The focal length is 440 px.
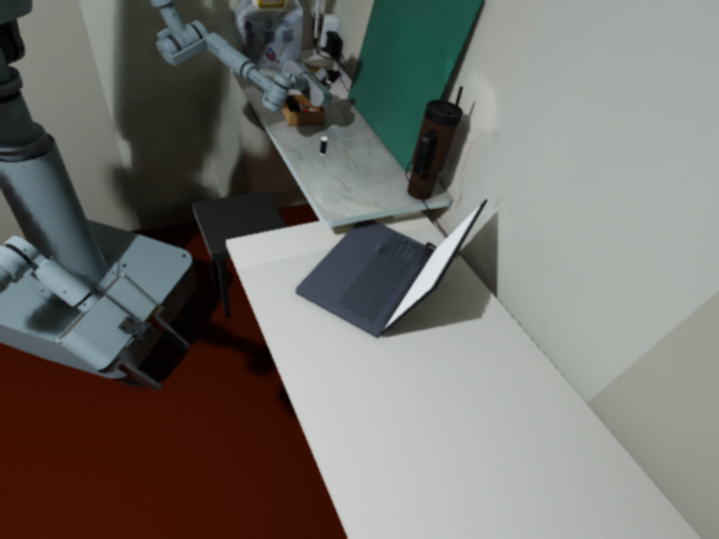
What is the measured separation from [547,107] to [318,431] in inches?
33.48

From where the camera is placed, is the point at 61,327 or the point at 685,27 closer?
the point at 685,27

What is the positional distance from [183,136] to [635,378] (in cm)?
188.3

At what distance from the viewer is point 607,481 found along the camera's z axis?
2.894 feet

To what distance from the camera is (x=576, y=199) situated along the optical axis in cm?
94.3

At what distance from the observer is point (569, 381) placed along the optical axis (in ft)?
3.475

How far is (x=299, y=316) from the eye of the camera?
1.039 metres

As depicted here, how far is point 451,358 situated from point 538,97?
631 millimetres

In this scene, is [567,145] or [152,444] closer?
[567,145]

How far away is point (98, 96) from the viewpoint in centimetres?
166.9

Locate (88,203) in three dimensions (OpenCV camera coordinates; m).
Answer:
(-1.220, -0.295, 1.956)

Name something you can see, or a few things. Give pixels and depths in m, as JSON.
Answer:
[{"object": "laptop", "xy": [397, 268], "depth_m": 1.175}, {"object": "brown tumbler", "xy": [429, 156], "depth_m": 1.187}, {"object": "stool", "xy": [234, 218], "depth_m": 1.669}]

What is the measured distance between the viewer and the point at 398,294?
1112mm

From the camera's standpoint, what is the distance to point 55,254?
4.294 feet

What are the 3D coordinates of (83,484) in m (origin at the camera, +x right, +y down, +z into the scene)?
(-0.877, 0.684, 1.384)

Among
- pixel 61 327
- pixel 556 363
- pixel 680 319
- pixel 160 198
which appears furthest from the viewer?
pixel 160 198

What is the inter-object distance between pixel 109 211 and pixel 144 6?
3.023 feet

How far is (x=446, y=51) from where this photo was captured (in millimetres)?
1179
